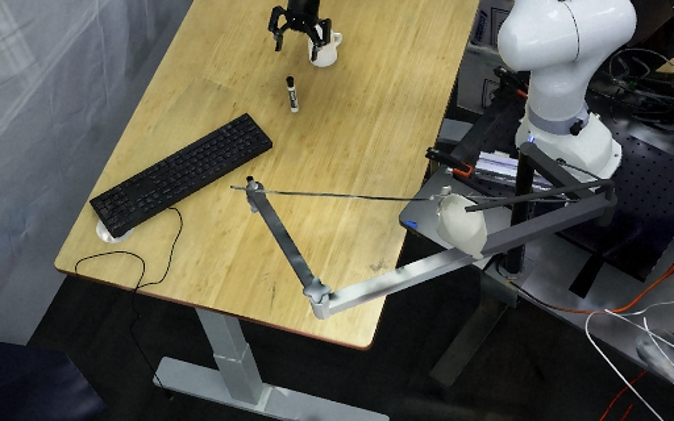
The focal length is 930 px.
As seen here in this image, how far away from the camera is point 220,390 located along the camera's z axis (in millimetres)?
2680

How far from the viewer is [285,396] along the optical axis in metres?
2.656

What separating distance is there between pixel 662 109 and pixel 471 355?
0.933 metres

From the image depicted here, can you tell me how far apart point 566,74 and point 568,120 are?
0.375ft

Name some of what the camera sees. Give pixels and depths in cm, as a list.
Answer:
- black keyboard (190, 176): 220.4 cm
- keyboard cable (170, 395): 245.0 cm

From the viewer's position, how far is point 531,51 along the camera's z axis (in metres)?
1.654

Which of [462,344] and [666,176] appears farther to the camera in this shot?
[462,344]

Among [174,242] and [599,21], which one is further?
[174,242]

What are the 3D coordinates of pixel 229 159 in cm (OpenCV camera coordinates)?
(-25.8, -12.2, 222.6)

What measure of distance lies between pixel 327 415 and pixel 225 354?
15.91 inches

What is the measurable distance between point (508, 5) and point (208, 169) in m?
1.107

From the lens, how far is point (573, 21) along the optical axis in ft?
5.410

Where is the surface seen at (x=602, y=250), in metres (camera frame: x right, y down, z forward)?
(0.540, 0.082, 1.889)

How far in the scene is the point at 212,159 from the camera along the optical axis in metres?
2.231

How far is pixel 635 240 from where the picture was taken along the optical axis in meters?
1.896

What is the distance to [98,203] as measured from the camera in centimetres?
218.6

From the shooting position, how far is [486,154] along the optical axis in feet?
6.543

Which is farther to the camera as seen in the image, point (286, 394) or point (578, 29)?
point (286, 394)
